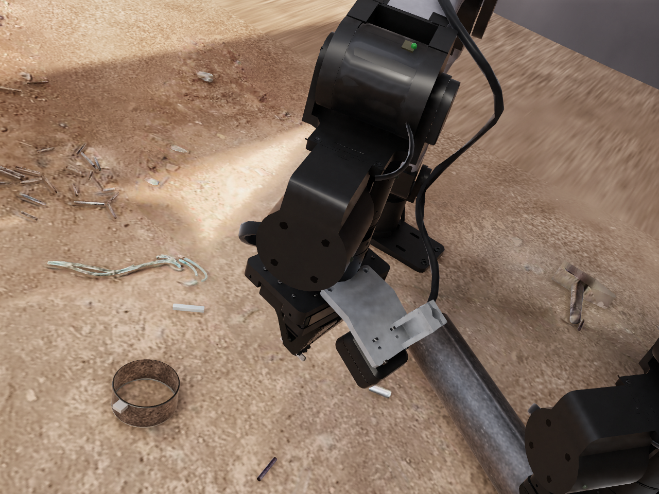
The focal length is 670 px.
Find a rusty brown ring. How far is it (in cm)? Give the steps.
Position in the image: (124, 375)
Edge pixels: (143, 427), (147, 359)
Size in the image = √((147 - 143)² + (427 - 359)²) = 68 px
True size ≈ 6.6 cm
Depth = focal length × true size / size in the image = 670 × 6.6 / 68 = 65.0 cm
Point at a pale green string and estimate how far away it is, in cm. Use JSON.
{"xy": [101, 274], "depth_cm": 75.3}
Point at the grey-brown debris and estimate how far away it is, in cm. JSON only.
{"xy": [566, 274], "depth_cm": 91.5}
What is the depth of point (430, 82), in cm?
38.8
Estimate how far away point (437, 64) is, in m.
0.39
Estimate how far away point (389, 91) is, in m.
0.39
